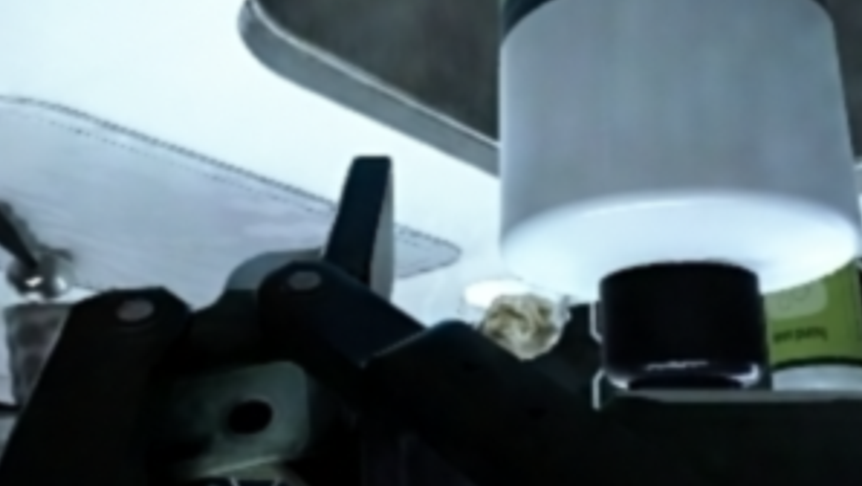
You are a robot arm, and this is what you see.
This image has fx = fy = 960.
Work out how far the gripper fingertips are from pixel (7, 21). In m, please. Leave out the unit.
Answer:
0.375
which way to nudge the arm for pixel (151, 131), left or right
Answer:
left
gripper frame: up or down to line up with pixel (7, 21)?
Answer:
down
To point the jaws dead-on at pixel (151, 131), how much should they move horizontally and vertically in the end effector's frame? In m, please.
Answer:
0.213 left and 0.144 down
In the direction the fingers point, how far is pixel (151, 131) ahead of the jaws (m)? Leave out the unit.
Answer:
0.365
